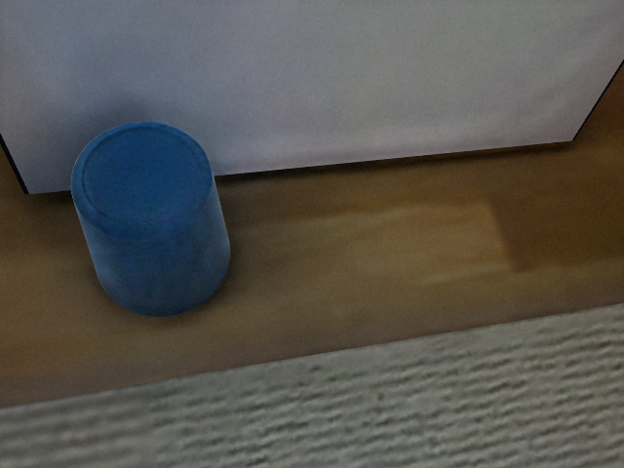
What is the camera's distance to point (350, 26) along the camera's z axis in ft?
0.92

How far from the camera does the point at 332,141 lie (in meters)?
0.34

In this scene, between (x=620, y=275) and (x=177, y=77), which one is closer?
(x=177, y=77)

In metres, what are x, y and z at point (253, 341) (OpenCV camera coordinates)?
(-0.032, 0.058, 0.319)

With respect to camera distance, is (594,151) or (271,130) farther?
(594,151)

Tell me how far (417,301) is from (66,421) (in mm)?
195

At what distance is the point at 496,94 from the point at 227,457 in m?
0.24

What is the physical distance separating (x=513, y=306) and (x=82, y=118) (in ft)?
0.84

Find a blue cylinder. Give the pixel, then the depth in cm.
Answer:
[154, 216], 25.2 cm

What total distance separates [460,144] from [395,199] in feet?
0.18

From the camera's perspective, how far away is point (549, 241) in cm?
36.8

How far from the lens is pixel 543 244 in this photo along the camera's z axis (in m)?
0.37

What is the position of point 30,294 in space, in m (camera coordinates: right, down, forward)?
(-0.151, 0.033, 0.318)

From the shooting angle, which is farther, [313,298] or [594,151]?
[594,151]

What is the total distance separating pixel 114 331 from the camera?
31.4 centimetres

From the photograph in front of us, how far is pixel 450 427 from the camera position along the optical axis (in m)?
0.30

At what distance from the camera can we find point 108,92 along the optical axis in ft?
0.93

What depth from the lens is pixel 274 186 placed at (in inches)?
14.33
